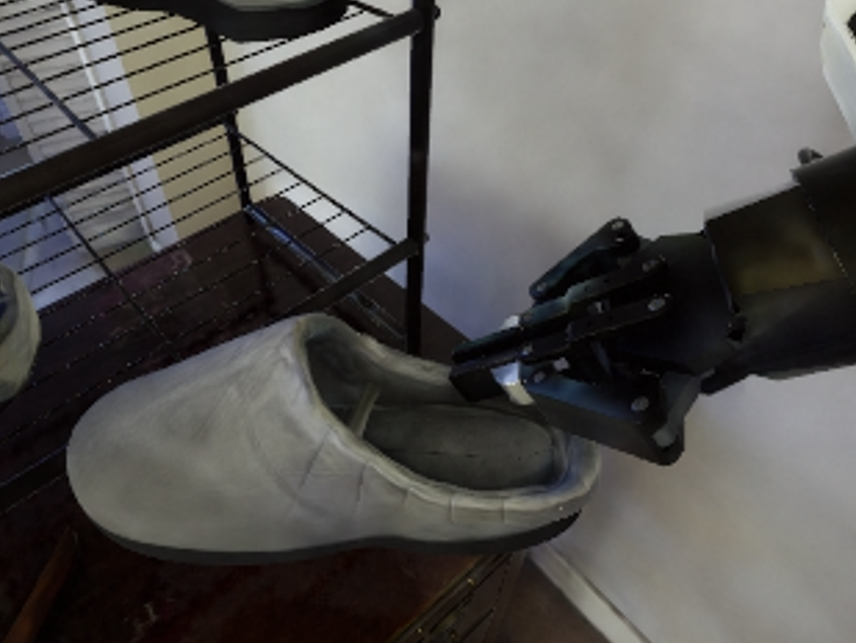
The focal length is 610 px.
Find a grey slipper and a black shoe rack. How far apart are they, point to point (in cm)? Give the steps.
Grey slipper: pixel (217, 486), depth ≈ 26.5 cm
Black shoe rack: pixel (4, 195), depth ≈ 25.8 cm
Difference across the image ≈ 15.3 cm
Depth difference = 26.5 - 25.8 = 0.7 cm
Straight-line distance = sqrt(difference across the image^2 + depth difference^2) = sqrt(15.3^2 + 0.7^2) = 15.3 cm
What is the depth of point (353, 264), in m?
0.683
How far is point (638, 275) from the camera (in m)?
0.260
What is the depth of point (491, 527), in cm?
26.0
